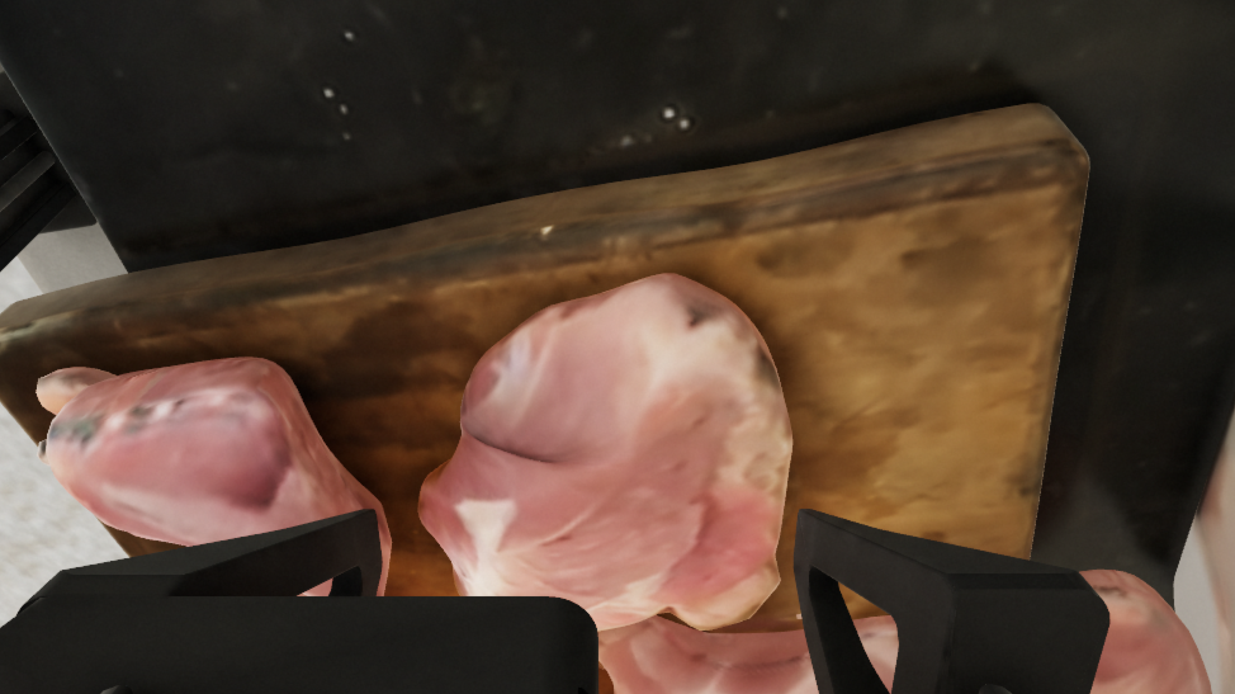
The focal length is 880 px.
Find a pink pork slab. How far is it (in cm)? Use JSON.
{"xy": [601, 401], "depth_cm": 20.9}
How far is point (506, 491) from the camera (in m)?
0.228
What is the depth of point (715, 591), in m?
0.275
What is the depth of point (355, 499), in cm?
25.8
